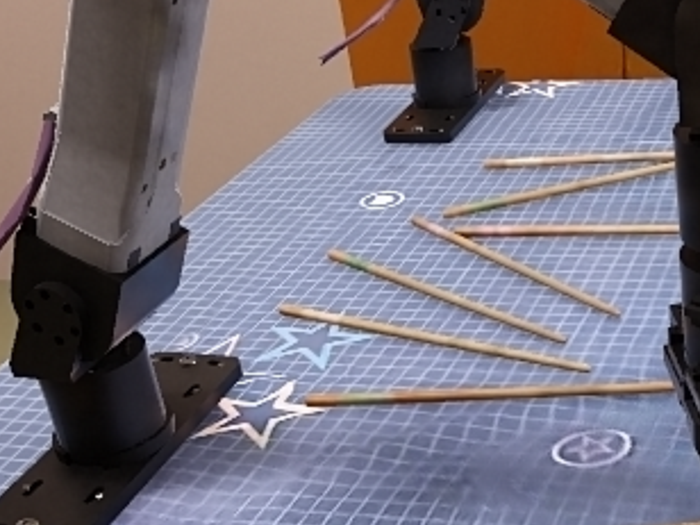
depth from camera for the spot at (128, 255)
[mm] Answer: roughly 634 mm
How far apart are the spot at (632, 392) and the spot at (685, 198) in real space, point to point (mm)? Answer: roughly 231 mm
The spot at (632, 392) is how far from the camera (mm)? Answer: roughly 700 mm
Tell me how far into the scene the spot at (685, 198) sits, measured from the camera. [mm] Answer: roughly 495 mm
